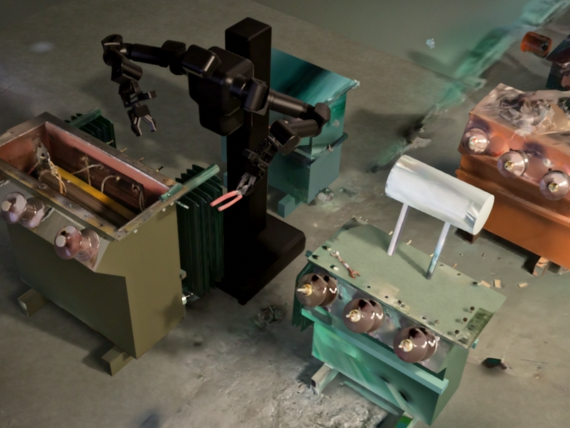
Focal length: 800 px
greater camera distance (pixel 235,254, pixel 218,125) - Pixel 235,254.
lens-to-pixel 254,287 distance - 4.24 metres.
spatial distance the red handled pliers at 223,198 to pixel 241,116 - 0.60 metres.
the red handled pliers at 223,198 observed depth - 3.36 metres.
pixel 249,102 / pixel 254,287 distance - 1.13 metres.
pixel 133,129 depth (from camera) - 3.51 metres.
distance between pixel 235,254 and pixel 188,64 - 1.24 metres.
